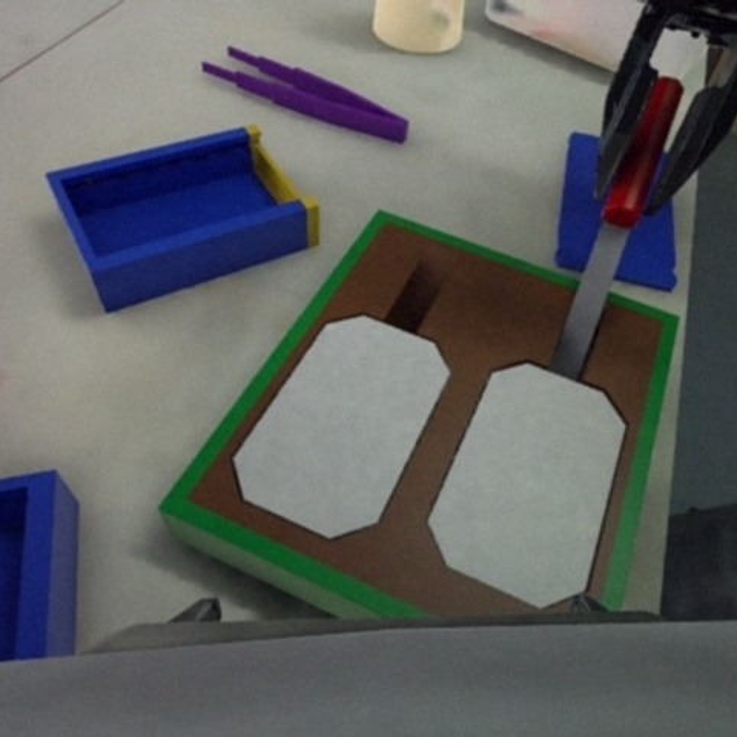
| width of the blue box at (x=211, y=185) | 10 cm |
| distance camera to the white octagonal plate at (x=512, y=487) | 21 cm |
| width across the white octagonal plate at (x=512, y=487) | 5 cm |
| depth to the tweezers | 35 cm |
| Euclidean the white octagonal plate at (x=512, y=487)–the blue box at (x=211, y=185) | 22 cm |
